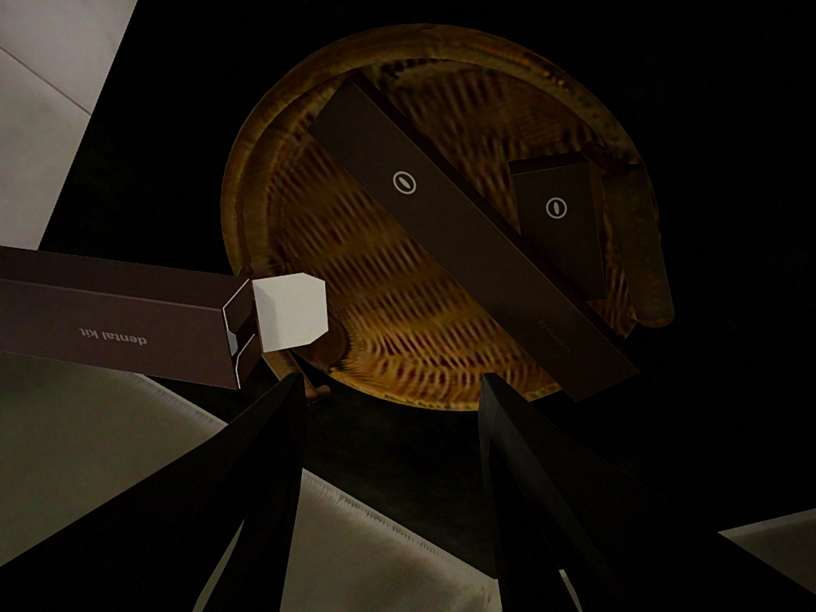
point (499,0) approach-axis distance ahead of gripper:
6 inches
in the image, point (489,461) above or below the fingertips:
Below
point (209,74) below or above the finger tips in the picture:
Above
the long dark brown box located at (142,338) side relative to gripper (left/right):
Left
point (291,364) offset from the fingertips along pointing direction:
5 inches
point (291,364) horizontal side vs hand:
Left
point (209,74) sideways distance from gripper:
3 inches to the left
